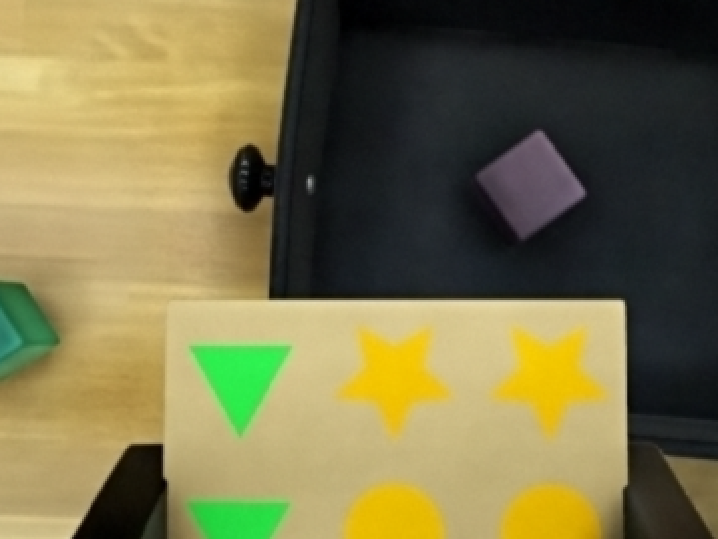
1. Say the depth of the purple cube @ <526, 207>. In centimetres, please. Answer in a sentence.
The camera is separated from the purple cube @ <526, 207> by 20 centimeters.
2. Say the depth of point <388, 156>. In centimetres, please. Answer in a sentence.
The camera is separated from point <388, 156> by 23 centimeters.
3. Say the depth of point <448, 486>. In centimetres, please. Answer in a sentence.
The camera is separated from point <448, 486> by 8 centimeters.
4. Say the depth of point <424, 323>. In centimetres, please. Answer in a sentence.
The camera is separated from point <424, 323> by 8 centimeters.
5. Say the depth of point <28, 444>. In centimetres, please. Answer in a sentence.
The camera is separated from point <28, 444> by 24 centimeters.
6. Say the depth of point <362, 538>. In centimetres, please. Answer in a sentence.
The camera is separated from point <362, 538> by 8 centimeters.
